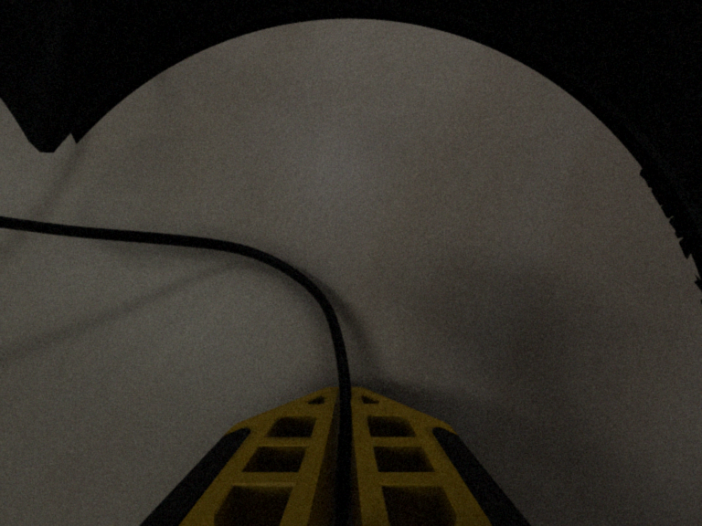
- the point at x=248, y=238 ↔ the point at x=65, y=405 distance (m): 0.097
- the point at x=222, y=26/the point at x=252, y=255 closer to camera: point at x=222, y=26
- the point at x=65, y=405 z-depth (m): 0.093
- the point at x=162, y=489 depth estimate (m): 0.086
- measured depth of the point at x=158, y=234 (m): 0.091
